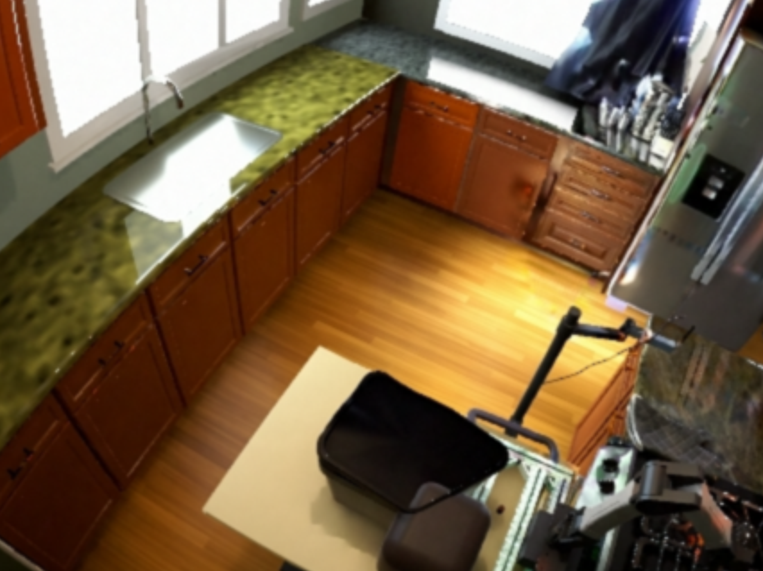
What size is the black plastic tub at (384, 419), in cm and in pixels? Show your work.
Real span ≈ 34.4 cm
Opposite edges: (341, 406), (470, 488)
Span in the image = √((470 - 341)² + (488 - 406)²) = 153 px
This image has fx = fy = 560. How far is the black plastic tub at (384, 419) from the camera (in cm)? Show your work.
Depth = focal length × real span / span in the image = 560 × 34.4 / 153 = 125.9 cm
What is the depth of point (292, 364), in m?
2.548
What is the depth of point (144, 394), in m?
1.789
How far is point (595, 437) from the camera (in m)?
2.031
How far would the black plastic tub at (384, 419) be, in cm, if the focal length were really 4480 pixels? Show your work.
Depth = focal length × real span / span in the image = 4480 × 34.4 / 153 = 1007.3 cm
